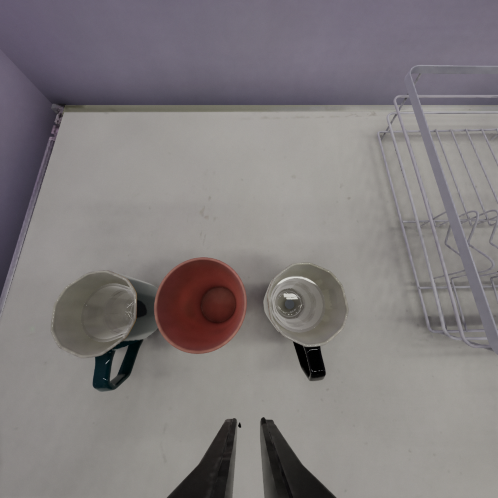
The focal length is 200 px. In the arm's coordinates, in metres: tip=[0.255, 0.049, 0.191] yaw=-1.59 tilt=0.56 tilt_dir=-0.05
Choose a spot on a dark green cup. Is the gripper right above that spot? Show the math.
Dark green cup: pixel (61, 322)
Going straight down, the gripper lands at: (246, 339)
Gap right in the image ~ -0.191 m
Gap up in the image ~ 0.032 m
Image right, in the arm's axes = (cos(yaw), sin(yaw)) = (cos(-1.59), sin(-1.59)) = (-0.019, -1.000)
Image up, in the arm's axes = (-sin(yaw), cos(yaw)) = (1.000, -0.019)
Move = gap right * image right + gap up * image up = -0.191 * (-0.019, -1.000) + 0.032 * (1.000, -0.019) = (0.036, 0.190) m
New position = tip + move = (0.255, 0.049) + (0.036, 0.190) = (0.291, 0.239) m
Distance to move = sqrt(0.036**2 + 0.190**2) = 0.193 m
Lined up (within 0.02 m)? 0.193 >= 0.02, so no
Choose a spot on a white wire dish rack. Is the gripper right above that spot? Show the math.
White wire dish rack: pixel (425, 134)
Going straight down, the gripper lands at: (246, 339)
Gap right in the image ~ 0.240 m
Gap up in the image ~ 0.269 m
Image right, in the arm's axes = (cos(yaw), sin(yaw)) = (cos(-1.59), sin(-1.59)) = (-0.019, -1.000)
Image up, in the arm's axes = (-sin(yaw), cos(yaw)) = (1.000, -0.019)
Move = gap right * image right + gap up * image up = 0.240 * (-0.019, -1.000) + 0.269 * (1.000, -0.019) = (0.264, -0.245) m
New position = tip + move = (0.255, 0.049) + (0.264, -0.245) = (0.519, -0.196) m
Distance to move = sqrt(0.264**2 + (-0.245)**2) = 0.360 m
Lined up (within 0.02 m)? 0.360 >= 0.02, so no
